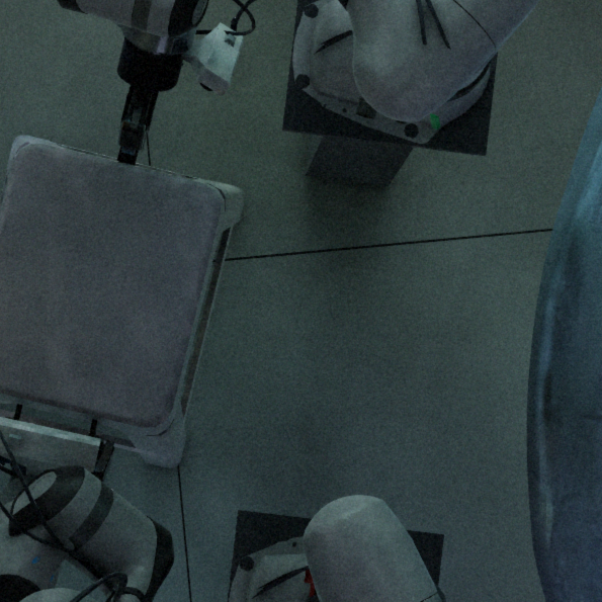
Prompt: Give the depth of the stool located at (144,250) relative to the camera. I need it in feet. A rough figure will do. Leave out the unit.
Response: 14

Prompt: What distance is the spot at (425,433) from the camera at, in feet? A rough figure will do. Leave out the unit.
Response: 16

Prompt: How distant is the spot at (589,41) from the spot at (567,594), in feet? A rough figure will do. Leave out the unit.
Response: 3

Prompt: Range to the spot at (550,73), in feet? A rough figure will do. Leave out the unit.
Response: 16

